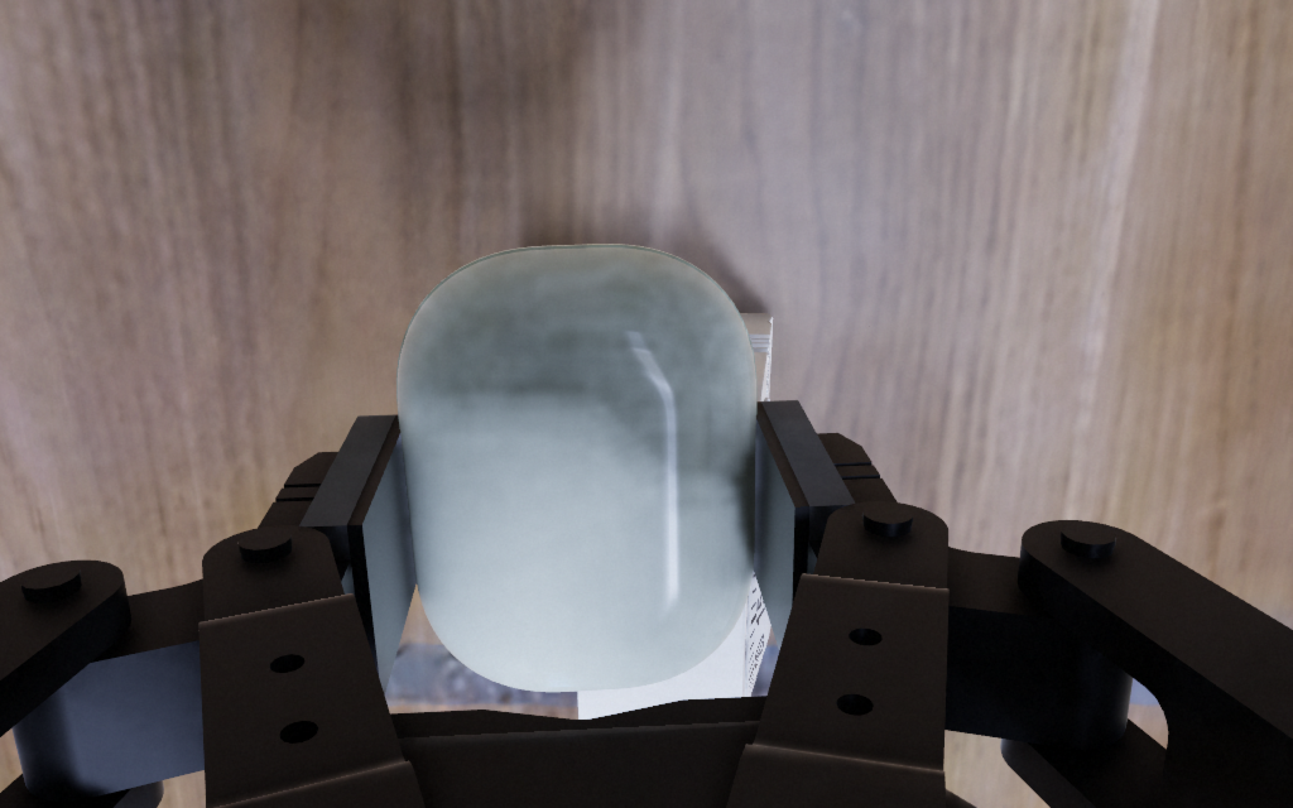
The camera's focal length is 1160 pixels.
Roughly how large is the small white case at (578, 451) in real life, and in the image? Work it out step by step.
Actual size ~ 5.8 cm
Opposite edges: (571, 245), (587, 690)
Size in pixels = sqrt((587 - 571)**2 + (690 - 245)**2) = 445 px
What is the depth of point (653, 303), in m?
0.14
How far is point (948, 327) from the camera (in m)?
0.28
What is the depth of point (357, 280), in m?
0.27
